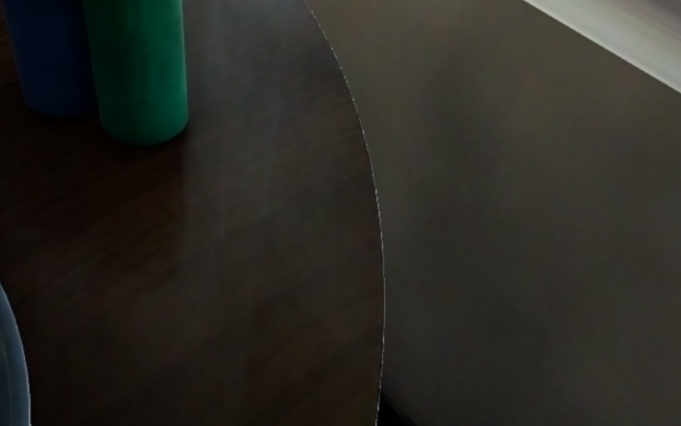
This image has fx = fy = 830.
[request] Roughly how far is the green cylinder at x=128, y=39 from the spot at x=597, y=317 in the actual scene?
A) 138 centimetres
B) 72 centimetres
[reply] B)
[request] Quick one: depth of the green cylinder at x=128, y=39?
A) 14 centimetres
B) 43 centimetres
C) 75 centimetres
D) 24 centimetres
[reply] D)
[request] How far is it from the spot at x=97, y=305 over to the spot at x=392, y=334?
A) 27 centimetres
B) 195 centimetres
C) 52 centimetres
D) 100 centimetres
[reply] D)
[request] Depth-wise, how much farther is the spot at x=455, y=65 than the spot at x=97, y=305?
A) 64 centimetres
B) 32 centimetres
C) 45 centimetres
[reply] A)
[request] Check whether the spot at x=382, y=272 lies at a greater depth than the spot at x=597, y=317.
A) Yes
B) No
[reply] B)
